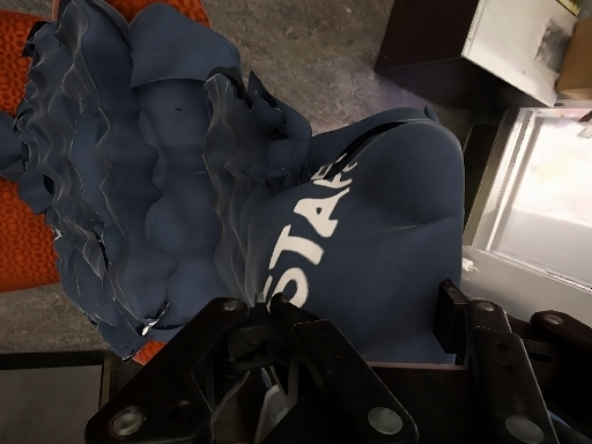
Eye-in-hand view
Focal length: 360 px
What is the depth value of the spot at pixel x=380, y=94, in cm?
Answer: 152.7 centimeters
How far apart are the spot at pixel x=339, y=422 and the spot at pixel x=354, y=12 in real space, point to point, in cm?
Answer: 157.4 centimeters
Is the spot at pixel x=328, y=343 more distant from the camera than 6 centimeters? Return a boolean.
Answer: True
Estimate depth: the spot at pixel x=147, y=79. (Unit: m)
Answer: 0.287 meters
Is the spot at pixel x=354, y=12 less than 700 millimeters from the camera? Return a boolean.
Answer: False
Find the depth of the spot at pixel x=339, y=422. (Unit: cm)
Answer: 7.1 centimeters
